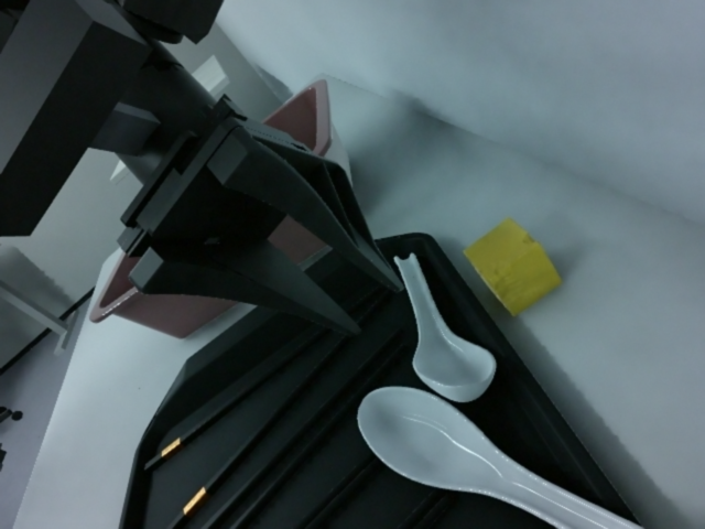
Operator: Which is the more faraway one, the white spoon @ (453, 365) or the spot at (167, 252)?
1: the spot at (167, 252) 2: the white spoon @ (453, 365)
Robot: 2: the white spoon @ (453, 365)
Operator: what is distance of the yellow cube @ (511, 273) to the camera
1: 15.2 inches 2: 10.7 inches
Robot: 2: 10.7 inches
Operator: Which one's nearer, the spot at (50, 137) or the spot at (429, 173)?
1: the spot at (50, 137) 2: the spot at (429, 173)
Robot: 1: the spot at (50, 137)
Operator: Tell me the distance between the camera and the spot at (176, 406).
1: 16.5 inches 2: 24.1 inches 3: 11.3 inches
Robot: 1: 16.5 inches
